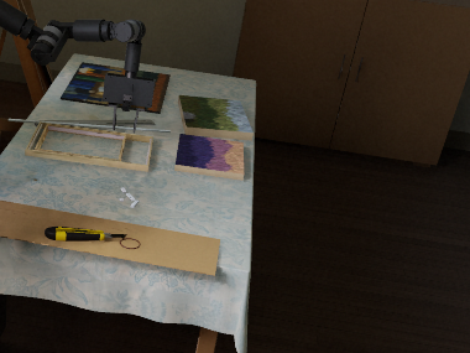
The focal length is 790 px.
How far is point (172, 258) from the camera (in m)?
2.031
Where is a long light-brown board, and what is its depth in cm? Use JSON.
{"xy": [205, 254], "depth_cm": 206.5}
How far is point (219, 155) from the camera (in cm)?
259.0
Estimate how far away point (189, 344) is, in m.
3.035
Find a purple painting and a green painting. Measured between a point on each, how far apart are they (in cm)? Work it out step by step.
Purple painting: pixel (202, 149), depth ≈ 261.9 cm
Green painting: pixel (228, 119), depth ≈ 285.9 cm
Offset across the image ≈ 19.3 cm
Depth offset = 285.9 - 261.9 = 24.0 cm
Distance = √(offset across the image² + depth offset²) = √(19.3² + 24.0²) = 30.8 cm
